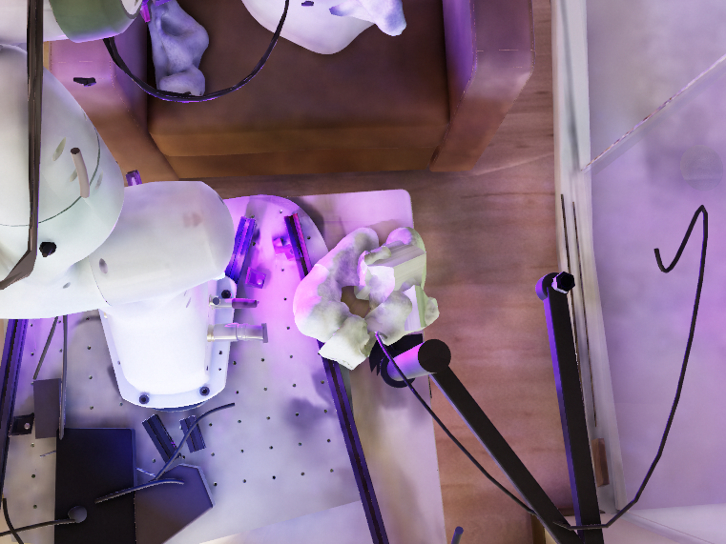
What's the distance from my viewpoint to the crumpled cloth at (x=391, y=12)? (in mm)
~1223 mm
Under 1000 mm from the camera, the surface at (x=484, y=520)?
no
So is the surface at (x=484, y=453) further from the camera than 3000 mm, would you say?
no
How far apart are the surface at (x=78, y=211) and the crumpled cloth at (x=391, y=12) in real space, point to point? (in mm)
~740 mm
